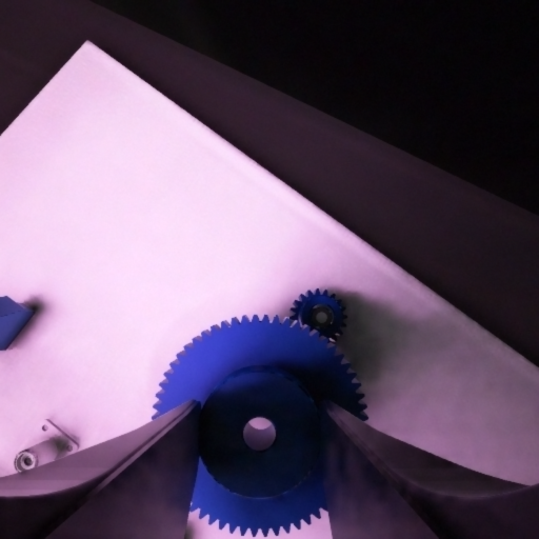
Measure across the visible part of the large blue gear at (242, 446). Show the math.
Real size: about 6.2 cm
Opposite edges: (208, 524), (299, 322)
Apparent size = sqrt((299 - 208)^2 + (524 - 322)^2) = 222 px
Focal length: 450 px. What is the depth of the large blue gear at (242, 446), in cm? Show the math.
Distance = focal length * real size / apparent size = 450 * 6.2 / 222 = 12.6 cm
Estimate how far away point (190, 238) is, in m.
0.185
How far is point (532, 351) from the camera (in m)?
0.186
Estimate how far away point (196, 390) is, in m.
0.130
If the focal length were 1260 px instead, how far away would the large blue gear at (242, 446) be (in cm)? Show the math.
Distance = focal length * real size / apparent size = 1260 * 6.2 / 222 = 35.2 cm
